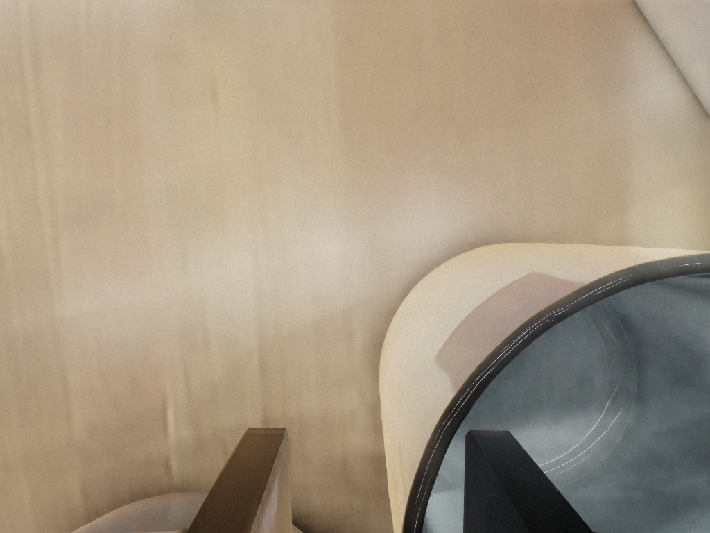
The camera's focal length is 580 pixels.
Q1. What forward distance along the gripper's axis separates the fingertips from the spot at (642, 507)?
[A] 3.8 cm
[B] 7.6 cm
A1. [A] 3.8 cm

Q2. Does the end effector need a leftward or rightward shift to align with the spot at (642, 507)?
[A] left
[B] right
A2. [B] right

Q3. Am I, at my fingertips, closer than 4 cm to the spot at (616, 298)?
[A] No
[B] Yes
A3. [A] No

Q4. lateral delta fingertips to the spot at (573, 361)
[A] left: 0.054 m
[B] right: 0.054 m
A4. [B] right: 0.054 m

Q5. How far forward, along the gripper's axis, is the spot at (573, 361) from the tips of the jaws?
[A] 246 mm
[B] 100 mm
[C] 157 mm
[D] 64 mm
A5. [D] 64 mm

